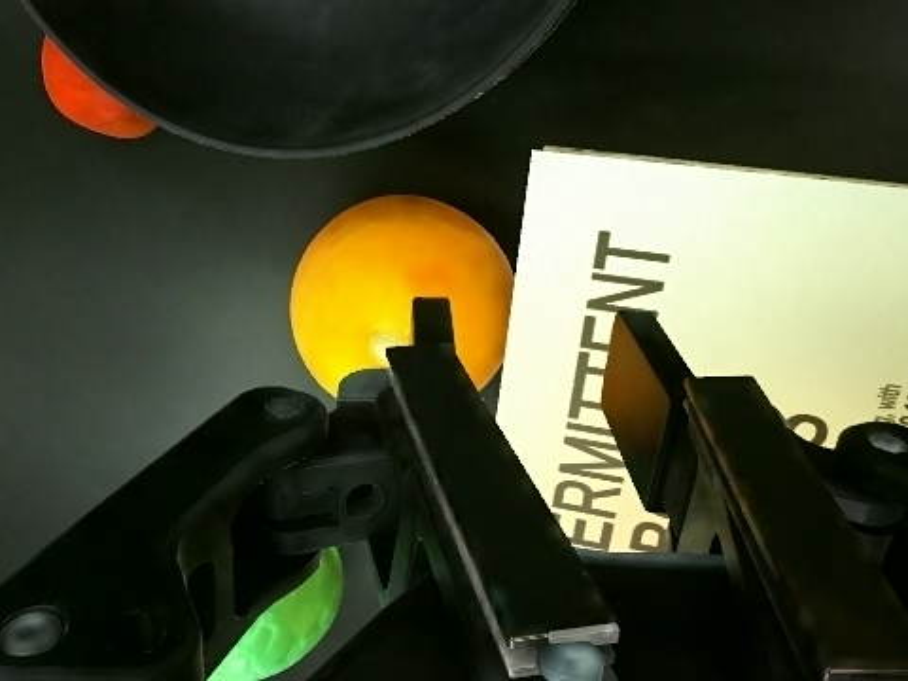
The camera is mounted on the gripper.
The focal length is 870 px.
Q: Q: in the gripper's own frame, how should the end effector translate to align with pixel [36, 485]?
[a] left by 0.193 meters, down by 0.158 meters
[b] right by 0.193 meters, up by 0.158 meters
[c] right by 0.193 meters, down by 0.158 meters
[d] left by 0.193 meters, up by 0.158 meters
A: [a]
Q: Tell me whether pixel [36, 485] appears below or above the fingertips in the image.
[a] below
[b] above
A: [a]
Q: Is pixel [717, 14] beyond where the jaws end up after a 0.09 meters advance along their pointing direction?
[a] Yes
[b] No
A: [a]
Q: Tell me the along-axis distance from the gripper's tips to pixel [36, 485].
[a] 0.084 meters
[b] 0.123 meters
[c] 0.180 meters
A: [c]
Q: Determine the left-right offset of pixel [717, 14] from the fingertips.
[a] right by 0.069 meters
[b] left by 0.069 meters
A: [a]
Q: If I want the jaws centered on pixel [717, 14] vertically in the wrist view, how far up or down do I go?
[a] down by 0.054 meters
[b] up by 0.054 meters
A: [b]
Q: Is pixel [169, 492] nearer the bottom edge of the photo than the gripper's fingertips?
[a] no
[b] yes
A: [b]
